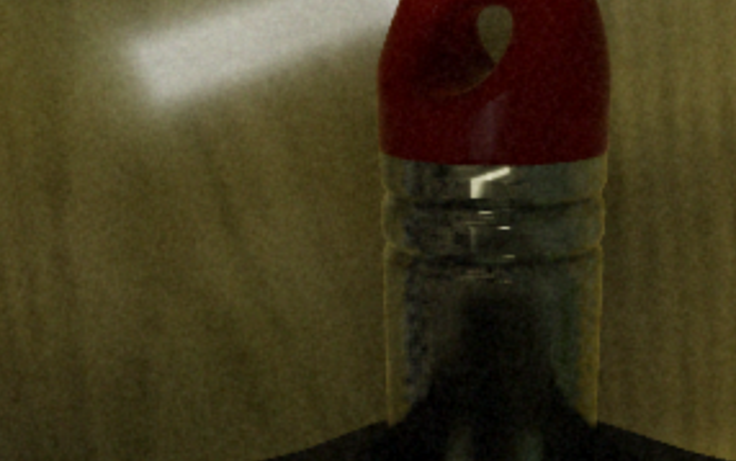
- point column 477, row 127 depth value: 8.8 cm
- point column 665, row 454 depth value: 8.4 cm
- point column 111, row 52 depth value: 16.7 cm
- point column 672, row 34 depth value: 15.5 cm
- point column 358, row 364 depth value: 18.0 cm
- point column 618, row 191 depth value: 16.4 cm
